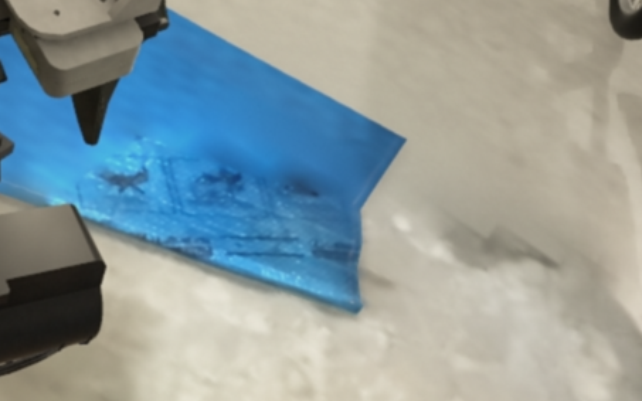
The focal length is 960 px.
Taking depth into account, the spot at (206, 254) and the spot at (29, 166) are 30 centimetres apart.
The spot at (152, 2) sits 39 centimetres from the camera.
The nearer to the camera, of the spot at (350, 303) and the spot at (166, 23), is the spot at (166, 23).
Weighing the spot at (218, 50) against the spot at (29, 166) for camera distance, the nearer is the spot at (29, 166).
